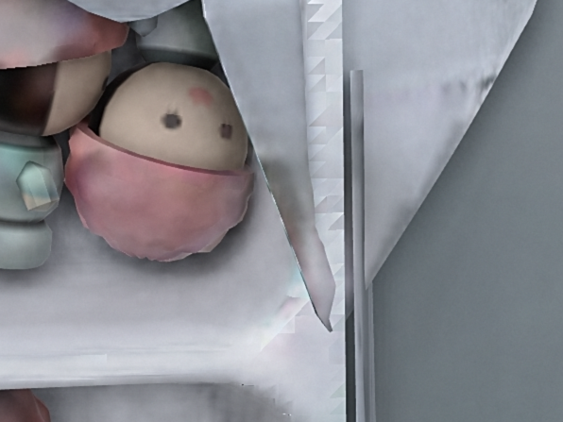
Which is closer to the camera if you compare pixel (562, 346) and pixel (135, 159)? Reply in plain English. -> Looks like pixel (135, 159).
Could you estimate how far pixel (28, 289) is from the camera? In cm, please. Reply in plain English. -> 13.3 cm.
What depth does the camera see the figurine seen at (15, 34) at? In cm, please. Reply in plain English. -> 11.9 cm or so.
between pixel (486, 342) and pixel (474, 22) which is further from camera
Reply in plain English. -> Farther: pixel (486, 342)
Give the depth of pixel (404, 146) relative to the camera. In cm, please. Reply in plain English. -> Roughly 12.1 cm from the viewpoint.
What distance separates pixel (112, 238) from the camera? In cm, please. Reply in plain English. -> It's roughly 12.8 cm from the lens.
